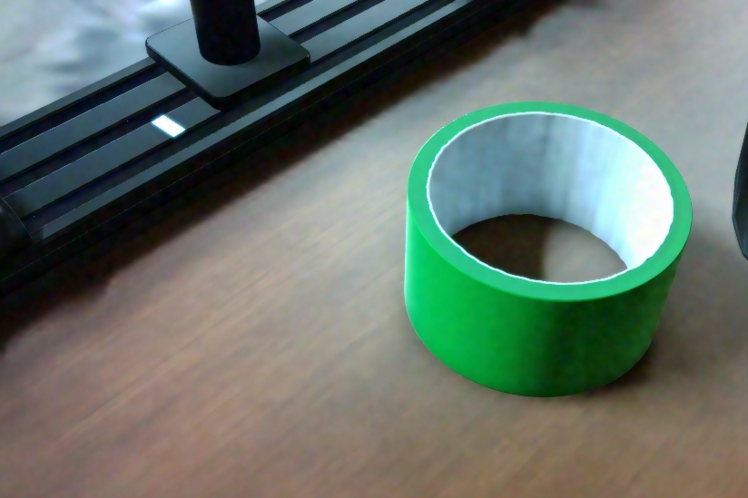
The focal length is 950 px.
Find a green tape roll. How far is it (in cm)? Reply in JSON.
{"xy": [494, 328], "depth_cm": 28.4}
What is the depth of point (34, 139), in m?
0.34
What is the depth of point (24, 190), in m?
0.32
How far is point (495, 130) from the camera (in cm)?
32.6
